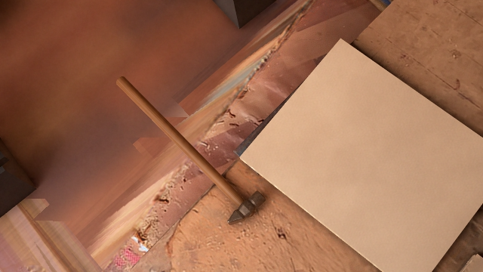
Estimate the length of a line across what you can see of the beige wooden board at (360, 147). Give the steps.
True span ≈ 31.6 cm
Endpoints: (293, 94), (463, 229)
Span in pixels = √((463 − 293)² + (229 − 94)²) = 217 px
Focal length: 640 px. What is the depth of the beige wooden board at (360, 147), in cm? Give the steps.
Depth = focal length × true span / span in pixels = 640 × 31.6 / 217 = 93.2 cm
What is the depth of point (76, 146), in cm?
115.7
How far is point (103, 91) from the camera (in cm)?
118.6
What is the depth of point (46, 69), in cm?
121.4
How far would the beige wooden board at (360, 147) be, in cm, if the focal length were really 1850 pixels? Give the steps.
Depth = focal length × true span / span in pixels = 1850 × 31.6 / 217 = 269.4 cm
